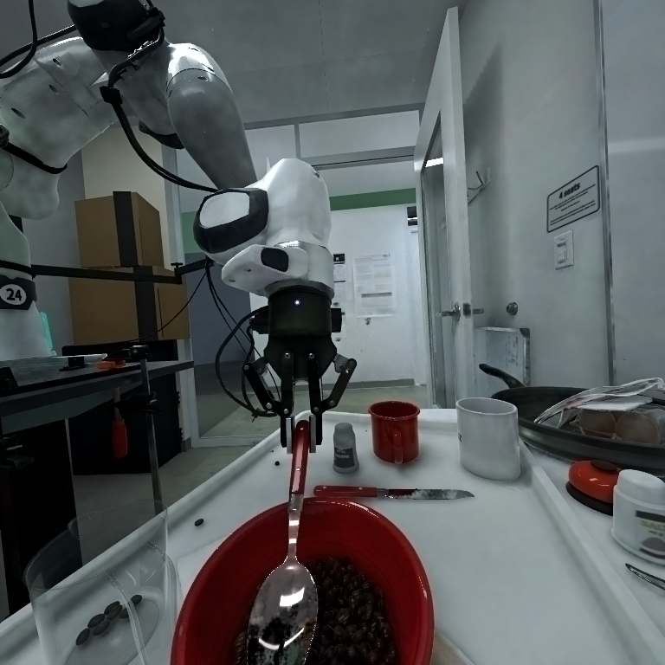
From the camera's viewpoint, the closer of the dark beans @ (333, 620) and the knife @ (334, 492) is the dark beans.
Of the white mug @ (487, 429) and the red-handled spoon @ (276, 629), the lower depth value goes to the red-handled spoon.
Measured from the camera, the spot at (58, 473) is 43 centimetres away.
